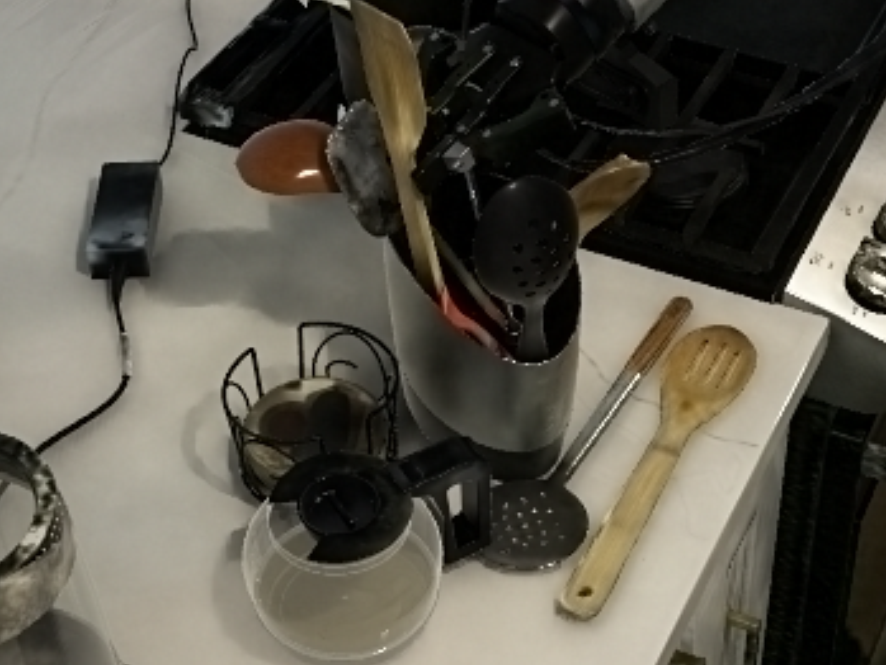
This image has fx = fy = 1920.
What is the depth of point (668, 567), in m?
1.294
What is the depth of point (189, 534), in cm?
132.2
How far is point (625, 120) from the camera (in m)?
1.637
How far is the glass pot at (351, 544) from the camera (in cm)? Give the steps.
Actual size ≈ 13.4 cm
Opposite edges: (357, 452), (384, 661)
Size in pixels = √((384 − 357)² + (661 − 452)²) = 211 px
Depth = focal length × actual size / size in pixels = 1920 × 13.4 / 211 = 121.9 cm
